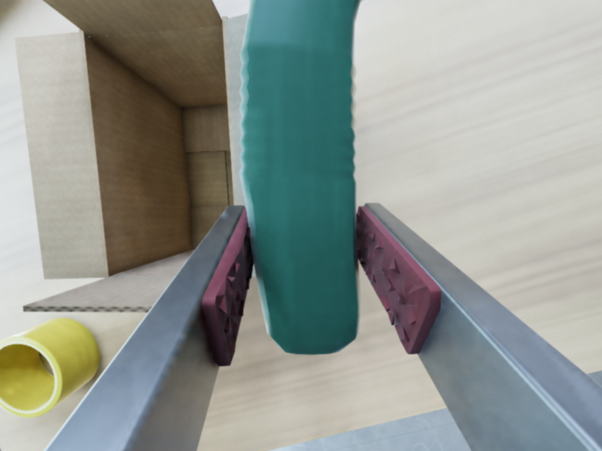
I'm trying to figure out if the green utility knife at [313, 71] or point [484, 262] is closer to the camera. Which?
I'd say the green utility knife at [313, 71].
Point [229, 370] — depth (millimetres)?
Roughly 261 mm.
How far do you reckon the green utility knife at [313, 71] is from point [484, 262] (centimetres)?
They're about 27.6 cm apart.
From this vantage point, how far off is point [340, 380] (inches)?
The camera is 9.9 in from point [340, 380].
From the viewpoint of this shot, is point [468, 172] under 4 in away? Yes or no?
no
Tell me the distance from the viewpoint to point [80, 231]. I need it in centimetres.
Approximately 14.8 cm.
